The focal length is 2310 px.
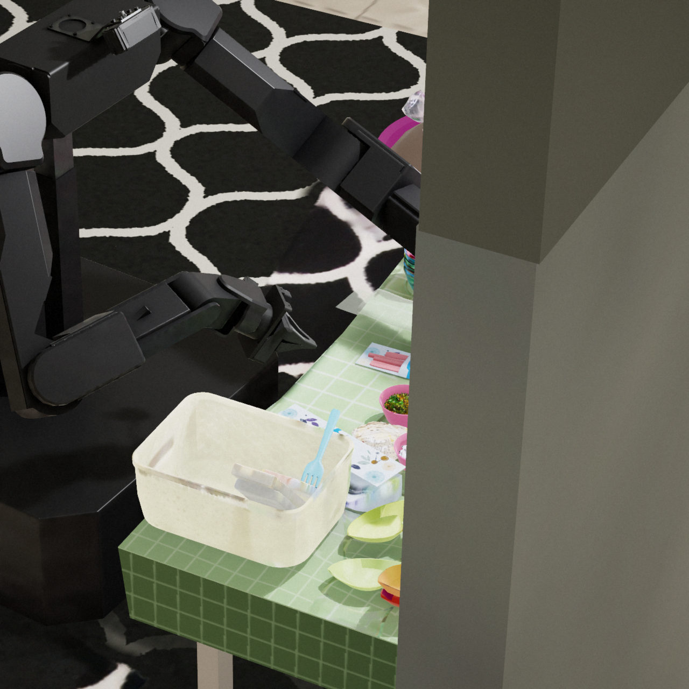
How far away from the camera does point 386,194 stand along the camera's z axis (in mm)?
3465

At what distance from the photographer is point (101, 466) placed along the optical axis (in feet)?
11.454

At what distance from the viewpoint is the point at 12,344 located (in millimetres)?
3140

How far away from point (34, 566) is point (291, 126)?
2.533 feet

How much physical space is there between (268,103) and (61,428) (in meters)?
0.597

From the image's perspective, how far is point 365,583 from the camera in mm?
3078

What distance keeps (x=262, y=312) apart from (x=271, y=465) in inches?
9.65

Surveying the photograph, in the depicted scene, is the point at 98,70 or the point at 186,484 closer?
the point at 186,484

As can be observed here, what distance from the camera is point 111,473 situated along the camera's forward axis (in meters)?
3.478

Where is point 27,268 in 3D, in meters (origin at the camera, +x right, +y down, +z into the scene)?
(-0.434, -0.103, 3.153)

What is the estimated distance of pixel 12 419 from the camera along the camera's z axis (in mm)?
3584

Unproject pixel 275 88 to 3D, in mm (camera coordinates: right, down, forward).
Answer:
(-104, -387, 3480)

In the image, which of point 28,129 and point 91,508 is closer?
point 28,129

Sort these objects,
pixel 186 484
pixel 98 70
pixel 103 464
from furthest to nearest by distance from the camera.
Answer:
pixel 103 464
pixel 98 70
pixel 186 484

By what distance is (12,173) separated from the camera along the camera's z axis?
10.350ft

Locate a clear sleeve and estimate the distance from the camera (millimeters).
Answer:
(387, 305), 3596 millimeters

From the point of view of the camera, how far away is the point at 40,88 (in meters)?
3.200

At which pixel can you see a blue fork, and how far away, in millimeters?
(317, 470), 3102 millimeters

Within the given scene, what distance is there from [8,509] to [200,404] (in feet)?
1.234
